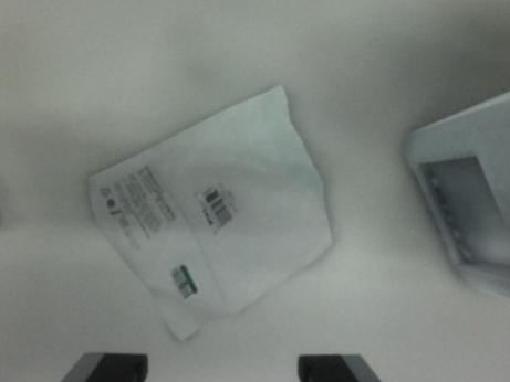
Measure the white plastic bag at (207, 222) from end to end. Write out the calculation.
True span ≈ 18.4 cm
Edges: (126, 263), (316, 168)
Apparent span = √((316 - 126)² + (263 - 168)²) = 212 px
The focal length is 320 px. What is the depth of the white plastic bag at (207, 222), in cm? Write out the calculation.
Distance = focal length · true span / apparent span = 320 · 18.4 / 212 = 27.8 cm
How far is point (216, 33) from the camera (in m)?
0.310
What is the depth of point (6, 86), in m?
0.285
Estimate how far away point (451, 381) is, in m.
0.293
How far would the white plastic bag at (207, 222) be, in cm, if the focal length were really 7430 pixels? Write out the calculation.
Distance = focal length · true span / apparent span = 7430 · 18.4 / 212 = 644.9 cm
